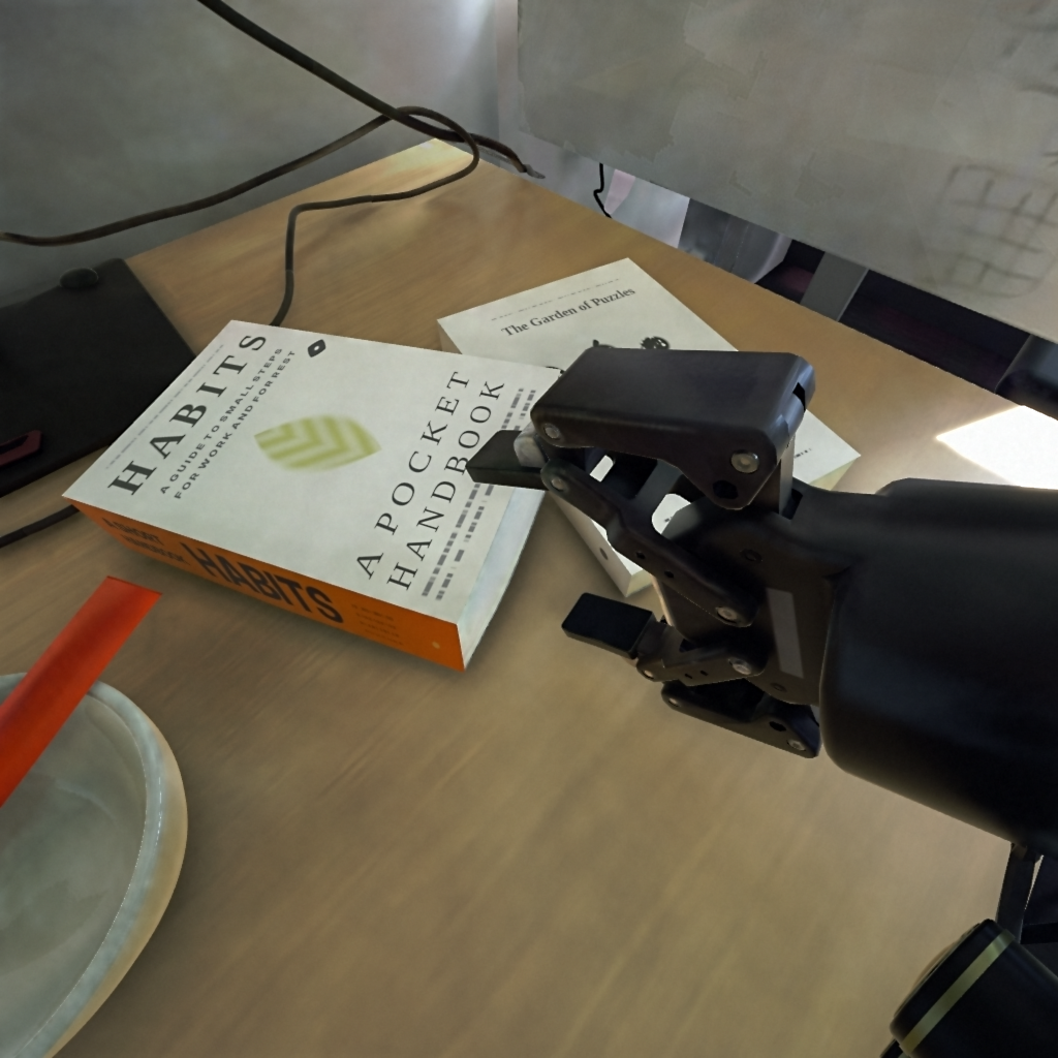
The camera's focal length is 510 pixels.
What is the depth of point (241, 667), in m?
0.258
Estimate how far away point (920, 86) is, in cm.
39.8
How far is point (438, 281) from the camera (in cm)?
44.1
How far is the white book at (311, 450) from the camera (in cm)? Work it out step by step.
Actual size ≈ 21.9 cm
Opposite edges: (159, 396), (531, 528)
Size in pixels = √((531 − 159)² + (528 − 396)²) = 395 px
Distance = focal length × actual size ÷ size in pixels = 510 × 21.9 ÷ 395 = 28.3 cm
